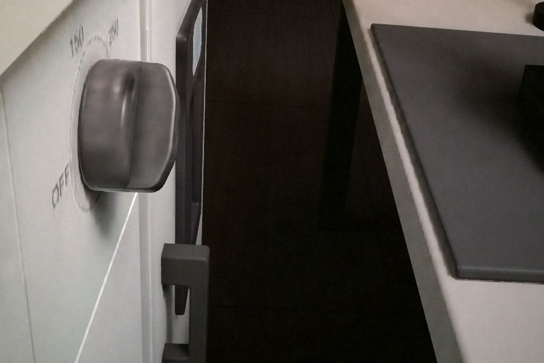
Set the gripper width for the oven knob: how wide is it? Round it. Spell it out.
Three centimetres
How far away from the viewer does the oven knob sit? Round it. Spell it out.
Nineteen centimetres
